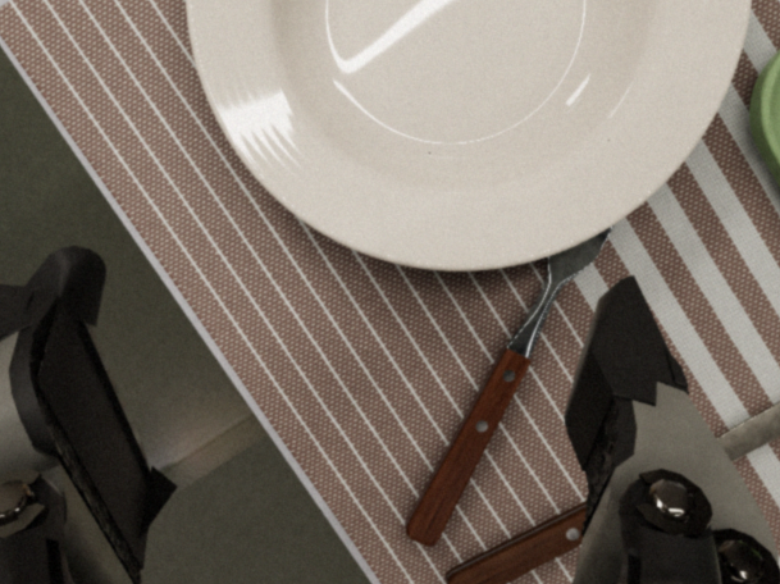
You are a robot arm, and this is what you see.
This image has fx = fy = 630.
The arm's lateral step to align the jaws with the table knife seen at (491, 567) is 73 mm right.
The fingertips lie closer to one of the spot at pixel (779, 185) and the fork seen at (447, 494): the fork.
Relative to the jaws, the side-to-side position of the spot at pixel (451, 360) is 55 mm right.
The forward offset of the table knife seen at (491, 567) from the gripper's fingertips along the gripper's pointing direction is 32 mm.
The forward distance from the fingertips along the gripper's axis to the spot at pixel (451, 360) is 97 mm.
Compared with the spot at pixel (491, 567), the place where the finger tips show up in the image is higher.
